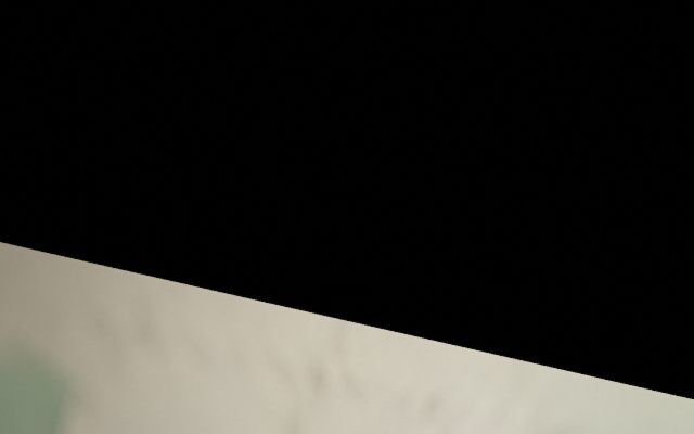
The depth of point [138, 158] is 7 ft.
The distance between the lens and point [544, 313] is 7 ft.
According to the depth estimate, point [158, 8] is 6 ft from the camera.
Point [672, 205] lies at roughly 6 ft from the camera.
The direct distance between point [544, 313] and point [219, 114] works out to 4 ft.
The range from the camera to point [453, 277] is 7 ft.
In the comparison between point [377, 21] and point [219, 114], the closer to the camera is point [377, 21].
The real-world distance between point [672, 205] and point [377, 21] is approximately 3 ft.
